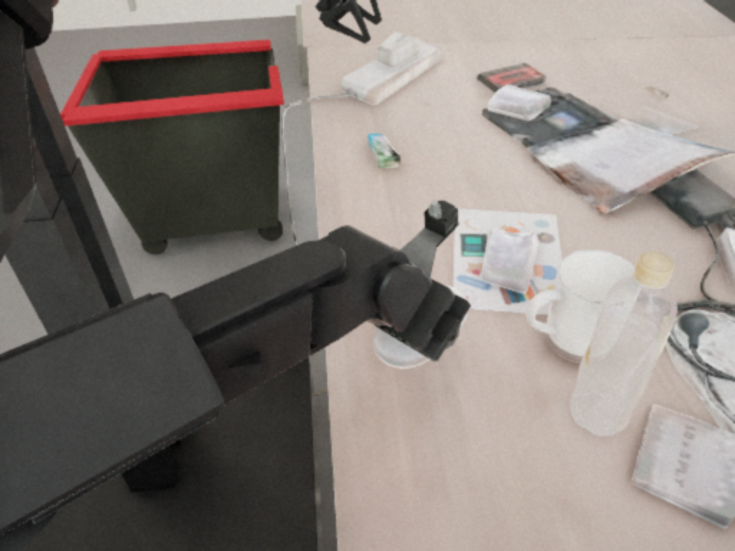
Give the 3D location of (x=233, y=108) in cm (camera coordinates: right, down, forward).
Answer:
(-34.5, -43.0, 163.1)

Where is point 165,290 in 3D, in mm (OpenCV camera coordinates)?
(-619, 46, 1946)

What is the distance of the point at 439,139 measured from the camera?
1124mm

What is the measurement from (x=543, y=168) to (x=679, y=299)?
32.9cm

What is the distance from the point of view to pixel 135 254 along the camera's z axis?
207.5 centimetres

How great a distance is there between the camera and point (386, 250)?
0.53m

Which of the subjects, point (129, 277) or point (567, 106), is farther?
point (129, 277)

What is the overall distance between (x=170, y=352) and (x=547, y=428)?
45.5cm

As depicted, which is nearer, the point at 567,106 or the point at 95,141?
the point at 567,106

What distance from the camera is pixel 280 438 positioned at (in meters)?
1.27

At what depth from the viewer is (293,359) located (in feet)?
1.58

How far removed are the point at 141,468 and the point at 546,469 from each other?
78.0 cm

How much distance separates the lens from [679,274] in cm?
85.5

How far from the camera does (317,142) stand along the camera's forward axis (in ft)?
3.70

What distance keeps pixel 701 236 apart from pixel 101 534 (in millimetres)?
1108

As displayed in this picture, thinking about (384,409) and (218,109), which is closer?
(384,409)

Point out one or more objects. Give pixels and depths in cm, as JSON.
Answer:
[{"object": "white power strip", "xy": [369, 91], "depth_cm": 121.0}, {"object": "clear water bottle", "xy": [633, 347], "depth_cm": 57.1}, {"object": "small shiny tissue pack", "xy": [513, 269], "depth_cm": 84.0}, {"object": "foil pouch", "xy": [635, 170], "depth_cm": 98.9}]

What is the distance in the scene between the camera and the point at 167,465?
1157 millimetres
